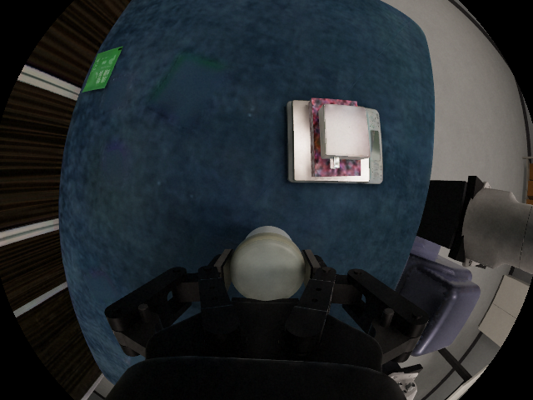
The pink patterned box at (355, 165) is positioned to the gripper's right.
The white block is positioned to the gripper's right.
The up/down offset of the pink patterned box at (355, 165) from the tool axis, in the gripper's own frame, is 84 millimetres up.
Along the tool axis, the white block sits beyond the tool tip by 34 millimetres.
The gripper's vertical error to the white block, expressed in its own frame, is 115 millimetres up.
